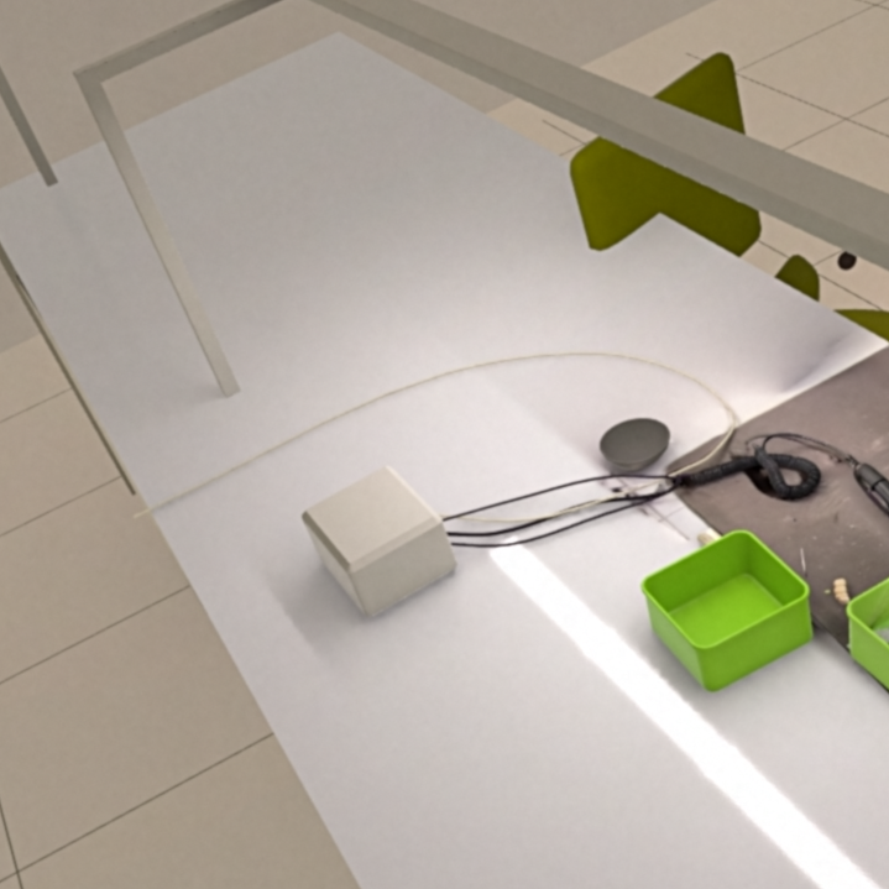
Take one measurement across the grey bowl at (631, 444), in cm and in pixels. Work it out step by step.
Actual span ≈ 8.7 cm
Opposite edges: (599, 443), (668, 443)
Span in the image = 668 - 599 = 69 px
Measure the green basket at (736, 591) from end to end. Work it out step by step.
Actual span ≈ 15.3 cm
Opposite edges: (665, 642), (794, 573)
Span in the image = √((794 - 665)² + (642 - 573)²) = 146 px
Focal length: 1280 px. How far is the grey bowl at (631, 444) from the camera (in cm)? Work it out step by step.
Depth = focal length · actual span / span in the image = 1280 · 8.7 / 69 = 161.4 cm
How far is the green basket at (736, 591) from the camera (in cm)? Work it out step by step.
Depth = focal length · actual span / span in the image = 1280 · 15.3 / 146 = 134.1 cm
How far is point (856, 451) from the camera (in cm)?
152.7
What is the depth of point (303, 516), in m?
1.574
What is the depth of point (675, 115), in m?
1.129
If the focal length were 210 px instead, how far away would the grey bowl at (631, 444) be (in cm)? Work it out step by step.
Depth = focal length · actual span / span in the image = 210 · 8.7 / 69 = 26.5 cm
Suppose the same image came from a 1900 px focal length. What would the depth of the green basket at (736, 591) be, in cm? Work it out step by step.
Depth = focal length · actual span / span in the image = 1900 · 15.3 / 146 = 199.1 cm
